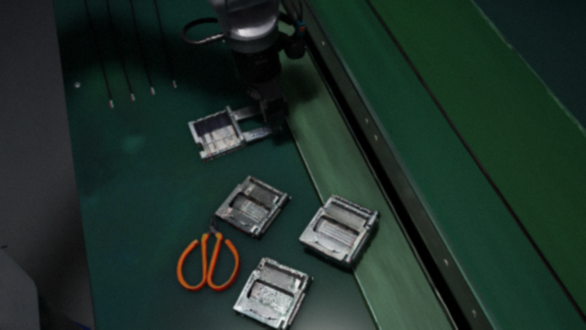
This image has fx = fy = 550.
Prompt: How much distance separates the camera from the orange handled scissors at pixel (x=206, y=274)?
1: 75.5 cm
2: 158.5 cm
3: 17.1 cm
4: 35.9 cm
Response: 1

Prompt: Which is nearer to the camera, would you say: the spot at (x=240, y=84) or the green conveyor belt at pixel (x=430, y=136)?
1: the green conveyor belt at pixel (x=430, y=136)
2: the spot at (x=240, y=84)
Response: 1

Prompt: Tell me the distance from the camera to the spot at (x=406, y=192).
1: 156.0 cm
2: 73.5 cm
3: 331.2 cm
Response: 2

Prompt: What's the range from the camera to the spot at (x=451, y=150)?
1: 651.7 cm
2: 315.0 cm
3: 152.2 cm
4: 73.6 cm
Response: 4

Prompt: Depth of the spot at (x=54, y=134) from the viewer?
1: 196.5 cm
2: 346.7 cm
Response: 1

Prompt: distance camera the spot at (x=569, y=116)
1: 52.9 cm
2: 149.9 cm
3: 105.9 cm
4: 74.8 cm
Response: 4

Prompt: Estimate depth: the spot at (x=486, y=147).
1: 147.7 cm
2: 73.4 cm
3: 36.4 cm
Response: 2

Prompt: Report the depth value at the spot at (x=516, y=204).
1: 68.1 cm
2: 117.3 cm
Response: 1

